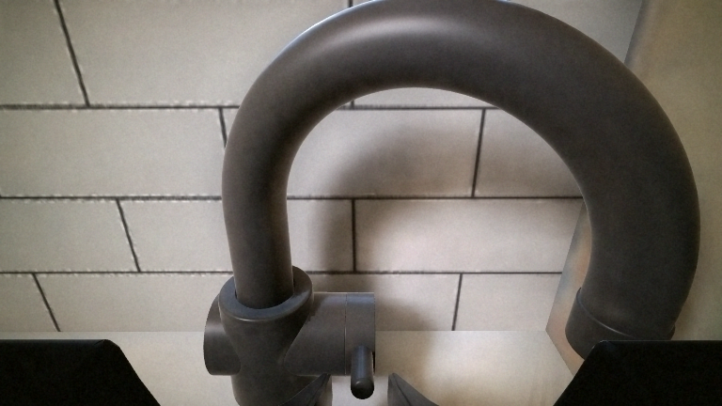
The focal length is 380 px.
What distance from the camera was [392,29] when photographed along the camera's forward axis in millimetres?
78

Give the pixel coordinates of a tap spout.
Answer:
(598, 119)

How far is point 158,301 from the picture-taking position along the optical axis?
181mm

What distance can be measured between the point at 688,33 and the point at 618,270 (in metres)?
0.075

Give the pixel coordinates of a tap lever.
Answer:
[366,346]

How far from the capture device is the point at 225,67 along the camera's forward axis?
0.135 meters

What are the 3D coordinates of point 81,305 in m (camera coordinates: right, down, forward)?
(-0.134, 0.049, 0.182)

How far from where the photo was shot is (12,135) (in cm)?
14.7

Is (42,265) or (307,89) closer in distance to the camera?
(307,89)

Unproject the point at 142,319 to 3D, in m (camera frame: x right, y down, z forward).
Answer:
(-0.107, 0.057, 0.186)

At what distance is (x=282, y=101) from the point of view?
0.309 ft

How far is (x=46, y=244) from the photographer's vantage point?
16.8 centimetres

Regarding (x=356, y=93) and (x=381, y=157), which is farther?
(x=381, y=157)

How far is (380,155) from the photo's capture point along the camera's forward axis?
149 mm

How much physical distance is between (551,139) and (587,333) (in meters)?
0.050

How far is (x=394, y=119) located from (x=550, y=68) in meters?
0.075

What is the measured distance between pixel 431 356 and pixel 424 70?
13.6 cm

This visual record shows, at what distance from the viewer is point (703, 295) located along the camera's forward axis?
0.101 meters

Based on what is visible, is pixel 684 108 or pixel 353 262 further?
pixel 353 262
